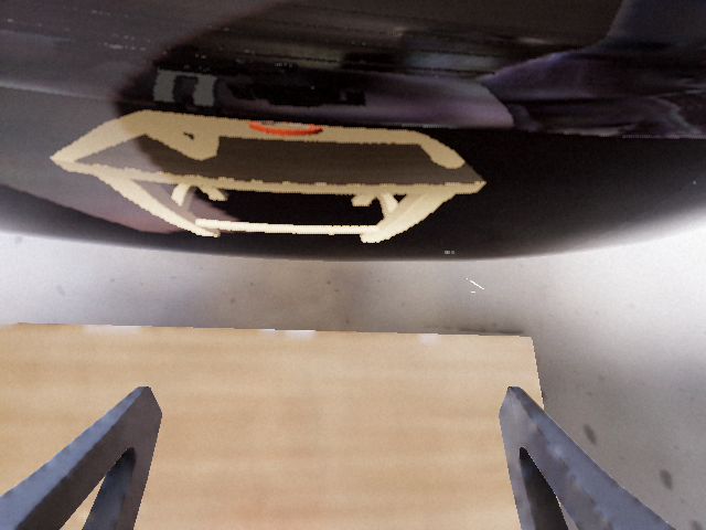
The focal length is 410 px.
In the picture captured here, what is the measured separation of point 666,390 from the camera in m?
0.856

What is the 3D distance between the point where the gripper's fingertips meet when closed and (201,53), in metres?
0.169

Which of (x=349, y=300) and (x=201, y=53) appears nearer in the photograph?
(x=201, y=53)

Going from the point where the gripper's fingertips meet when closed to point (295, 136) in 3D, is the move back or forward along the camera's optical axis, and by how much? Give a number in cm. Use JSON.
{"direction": "forward", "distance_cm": 10.4}

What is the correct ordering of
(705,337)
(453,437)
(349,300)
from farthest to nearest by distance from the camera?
(705,337)
(349,300)
(453,437)

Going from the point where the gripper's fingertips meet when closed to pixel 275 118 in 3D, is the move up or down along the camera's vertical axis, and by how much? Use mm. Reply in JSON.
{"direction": "up", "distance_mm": 114}

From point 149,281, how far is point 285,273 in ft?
0.856

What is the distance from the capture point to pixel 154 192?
263mm

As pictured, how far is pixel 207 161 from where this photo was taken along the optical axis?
0.235 m

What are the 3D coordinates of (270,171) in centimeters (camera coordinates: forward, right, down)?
(24.3, -4.9, -5.5)

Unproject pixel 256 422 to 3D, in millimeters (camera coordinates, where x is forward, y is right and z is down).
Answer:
(272, -64, 104)

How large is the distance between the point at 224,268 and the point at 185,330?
0.560 meters

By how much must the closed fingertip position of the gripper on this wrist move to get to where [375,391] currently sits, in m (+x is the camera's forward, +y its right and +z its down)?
(0.172, 0.023, 0.051)

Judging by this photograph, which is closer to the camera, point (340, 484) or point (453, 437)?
point (340, 484)

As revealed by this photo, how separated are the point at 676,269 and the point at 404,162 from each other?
104.2cm

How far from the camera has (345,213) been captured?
0.953 ft

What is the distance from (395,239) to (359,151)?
122mm

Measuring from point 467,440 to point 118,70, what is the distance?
11.79 inches

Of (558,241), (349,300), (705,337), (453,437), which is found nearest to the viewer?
(453,437)

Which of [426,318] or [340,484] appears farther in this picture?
[426,318]

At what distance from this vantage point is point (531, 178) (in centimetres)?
26.5

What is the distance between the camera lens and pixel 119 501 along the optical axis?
10.1cm

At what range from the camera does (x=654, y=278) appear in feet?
3.140

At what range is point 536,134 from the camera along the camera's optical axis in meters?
0.234

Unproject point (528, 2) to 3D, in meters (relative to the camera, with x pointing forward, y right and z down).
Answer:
(0.208, 0.089, -0.132)

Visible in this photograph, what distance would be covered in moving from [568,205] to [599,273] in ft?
2.501

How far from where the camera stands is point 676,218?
36.5cm
